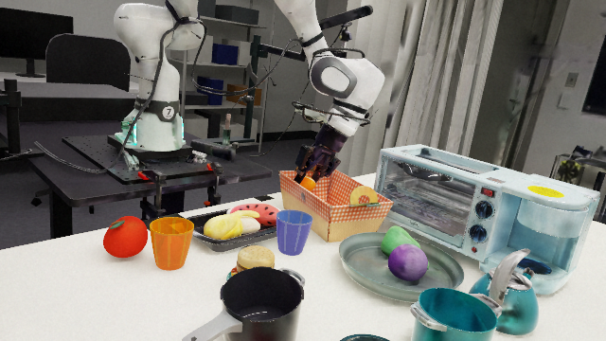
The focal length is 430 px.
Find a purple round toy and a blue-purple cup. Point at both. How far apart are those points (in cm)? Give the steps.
Purple round toy: at (409, 263), depth: about 82.2 cm
Blue-purple cup: at (293, 245), depth: about 89.1 cm
Offset in the image plane: about 22.5 cm
Depth offset = 89.1 - 82.2 = 6.9 cm
Total distance = sqrt(offset in the image plane^2 + depth offset^2) = sqrt(22.5^2 + 6.9^2) = 23.5 cm
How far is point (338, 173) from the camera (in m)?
1.208
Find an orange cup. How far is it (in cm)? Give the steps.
Pixel: (168, 246)
Edges: (171, 217), (171, 270)
Span in the image = 270 - 217 = 53 px
Physical span: about 10.2 cm
Distance = focal length * physical span / span in the image = 430 * 10.2 / 53 = 82.8 cm
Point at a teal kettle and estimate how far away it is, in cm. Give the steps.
Pixel: (525, 323)
Edges: (498, 264), (509, 334)
Span in the image = sqrt((509 - 498)^2 + (334 - 264)^2) = 71 px
Physical span: about 11.8 cm
Distance = focal length * physical span / span in the image = 430 * 11.8 / 71 = 71.5 cm
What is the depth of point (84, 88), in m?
1.845
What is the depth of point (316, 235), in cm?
102.2
